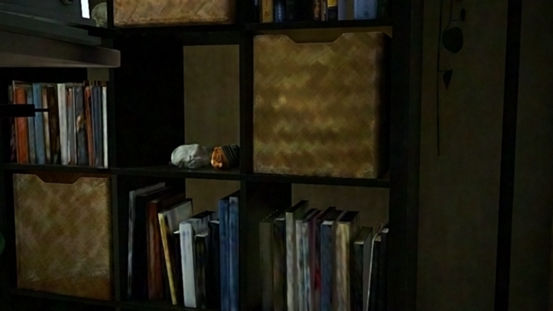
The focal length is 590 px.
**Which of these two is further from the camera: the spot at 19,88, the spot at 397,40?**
the spot at 19,88

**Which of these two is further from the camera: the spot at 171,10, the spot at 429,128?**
the spot at 429,128

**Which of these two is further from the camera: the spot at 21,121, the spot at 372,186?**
the spot at 21,121

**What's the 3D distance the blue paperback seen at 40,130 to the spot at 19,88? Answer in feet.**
about 0.4 feet

